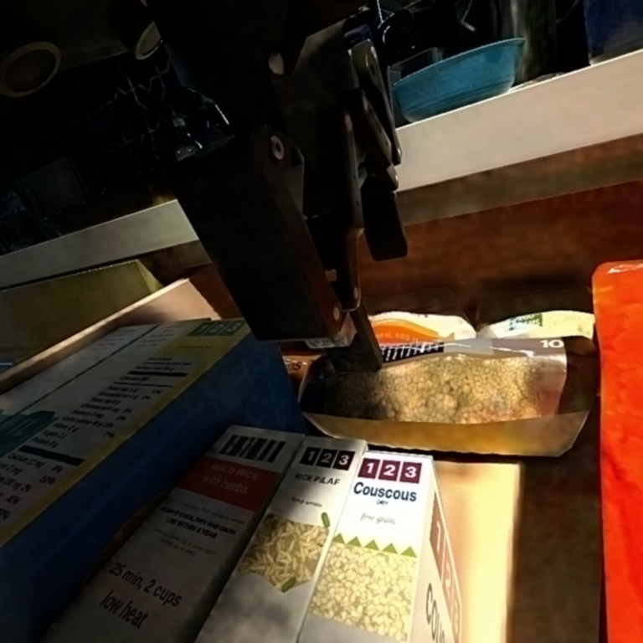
Input: Estimate depth: the white rice pilaf box near (314, 491). (Unit: inches) Answer in JSON.
Output: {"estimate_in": 5.1}
Input: Estimate depth: the point at (164, 56). (Unit: inches) Answer in JSON.
Output: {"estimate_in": 35.9}
Input: Estimate depth: the point at (29, 398). (Unit: inches) Answer in JSON.
Output: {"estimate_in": 8.2}
